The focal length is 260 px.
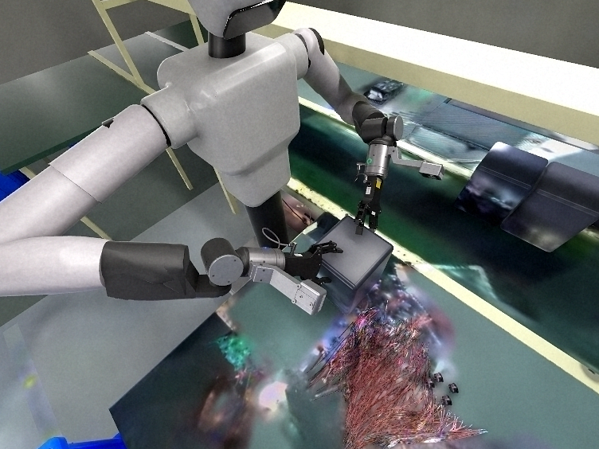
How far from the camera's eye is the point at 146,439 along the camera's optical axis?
58.6 cm

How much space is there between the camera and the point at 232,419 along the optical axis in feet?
1.959

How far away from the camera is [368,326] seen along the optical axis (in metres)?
0.694

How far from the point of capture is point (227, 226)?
1850mm

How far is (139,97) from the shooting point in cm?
154.1

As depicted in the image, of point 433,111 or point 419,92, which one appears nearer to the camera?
point 433,111

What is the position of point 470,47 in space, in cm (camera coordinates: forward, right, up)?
(62.6, 41.5, 43.0)

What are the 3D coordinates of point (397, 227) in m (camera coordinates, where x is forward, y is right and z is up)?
(0.885, 0.338, -0.010)

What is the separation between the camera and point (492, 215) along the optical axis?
834mm

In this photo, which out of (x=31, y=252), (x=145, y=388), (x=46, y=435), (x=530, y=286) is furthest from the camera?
(x=46, y=435)

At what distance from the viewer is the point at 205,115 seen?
1.565 ft

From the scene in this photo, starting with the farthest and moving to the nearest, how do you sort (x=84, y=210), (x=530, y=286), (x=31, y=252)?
(x=530, y=286) → (x=84, y=210) → (x=31, y=252)

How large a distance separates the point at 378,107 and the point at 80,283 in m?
1.376

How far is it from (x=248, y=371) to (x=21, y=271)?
0.496 metres

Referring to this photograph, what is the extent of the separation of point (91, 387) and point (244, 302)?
119.4 centimetres

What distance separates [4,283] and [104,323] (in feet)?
4.708

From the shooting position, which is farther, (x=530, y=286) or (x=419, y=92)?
(x=419, y=92)

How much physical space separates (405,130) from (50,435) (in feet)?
7.032

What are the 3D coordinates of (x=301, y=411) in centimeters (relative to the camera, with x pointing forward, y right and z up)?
(59.8, 0.5, -43.2)

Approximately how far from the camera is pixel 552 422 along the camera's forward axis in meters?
0.558

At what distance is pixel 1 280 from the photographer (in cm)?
34.7

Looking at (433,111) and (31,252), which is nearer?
(31,252)

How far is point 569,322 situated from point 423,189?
54.8 cm
